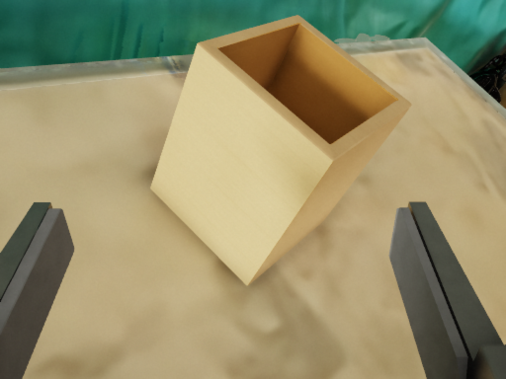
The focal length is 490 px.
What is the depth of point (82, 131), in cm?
29.0
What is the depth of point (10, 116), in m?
0.278
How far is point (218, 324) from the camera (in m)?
0.240
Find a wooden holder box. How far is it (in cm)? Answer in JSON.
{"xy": [246, 199], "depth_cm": 23.2}
